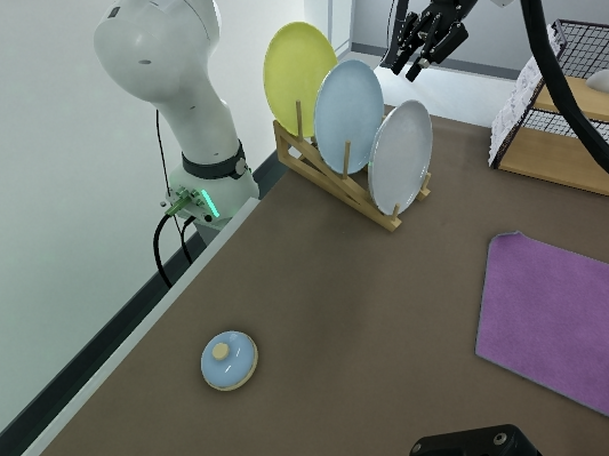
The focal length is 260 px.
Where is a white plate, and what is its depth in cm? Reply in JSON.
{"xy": [405, 145], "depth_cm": 45.0}
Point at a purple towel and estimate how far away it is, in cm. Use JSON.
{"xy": [594, 341], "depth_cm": 35.7}
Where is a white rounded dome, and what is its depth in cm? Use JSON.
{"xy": [599, 81], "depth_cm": 51.7}
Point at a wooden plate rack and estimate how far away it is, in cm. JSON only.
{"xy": [349, 193], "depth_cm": 49.2}
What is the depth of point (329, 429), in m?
0.30
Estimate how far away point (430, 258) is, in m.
0.44
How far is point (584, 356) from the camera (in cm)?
34.5
